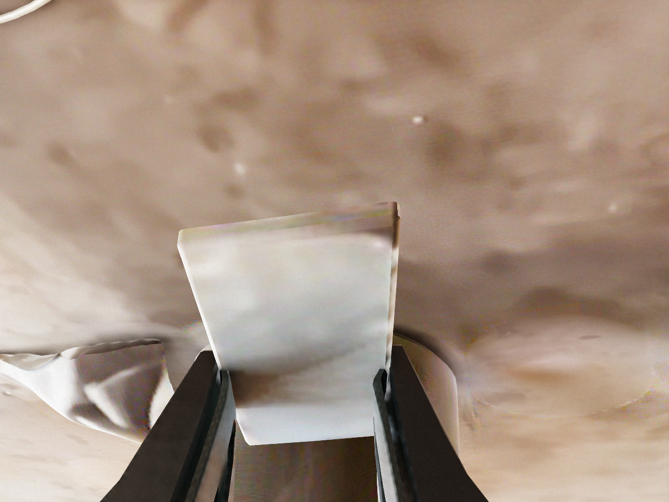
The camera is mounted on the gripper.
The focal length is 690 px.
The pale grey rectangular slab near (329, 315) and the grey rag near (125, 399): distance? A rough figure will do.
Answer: Going straight from the pale grey rectangular slab near (329, 315) to the grey rag near (125, 399) covers 21 cm.
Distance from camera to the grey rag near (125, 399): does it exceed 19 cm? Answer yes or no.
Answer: yes
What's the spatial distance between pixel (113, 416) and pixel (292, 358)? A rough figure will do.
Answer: A straight line from pixel (113, 416) to pixel (292, 358) would be 20 cm long.
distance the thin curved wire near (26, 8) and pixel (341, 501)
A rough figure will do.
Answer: The actual distance between the thin curved wire near (26, 8) and pixel (341, 501) is close to 16 cm.
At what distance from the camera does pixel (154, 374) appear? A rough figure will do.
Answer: Relative to the camera, pixel (154, 374) sits at a depth of 28 cm.
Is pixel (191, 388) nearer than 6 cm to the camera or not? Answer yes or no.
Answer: no
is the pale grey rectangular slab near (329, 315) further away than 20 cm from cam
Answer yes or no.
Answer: no
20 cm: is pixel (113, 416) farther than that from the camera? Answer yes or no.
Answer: yes
